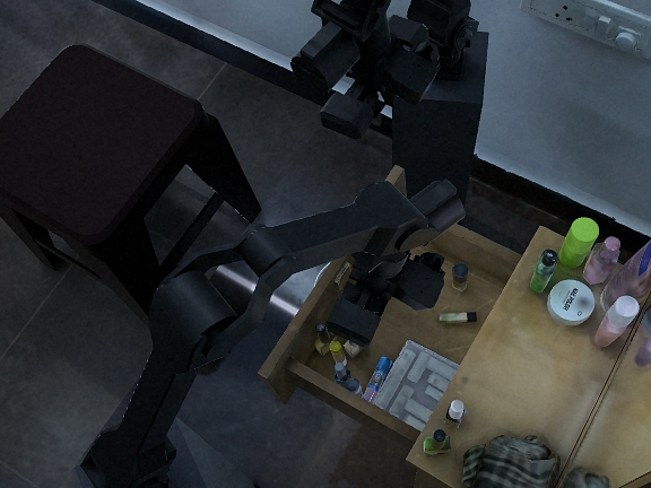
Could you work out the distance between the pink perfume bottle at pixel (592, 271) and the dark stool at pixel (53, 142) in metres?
0.977 m

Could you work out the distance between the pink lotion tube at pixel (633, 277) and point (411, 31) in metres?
0.416 m

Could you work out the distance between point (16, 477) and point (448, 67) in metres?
1.222 m

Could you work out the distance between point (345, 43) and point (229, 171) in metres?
0.774 m

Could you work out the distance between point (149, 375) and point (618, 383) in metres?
0.512 m

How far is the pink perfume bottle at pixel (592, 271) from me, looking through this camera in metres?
About 0.999 m from the camera.

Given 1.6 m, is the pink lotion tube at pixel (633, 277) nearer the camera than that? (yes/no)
yes

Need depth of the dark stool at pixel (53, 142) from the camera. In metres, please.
The dark stool at pixel (53, 142) sits about 1.420 m away.

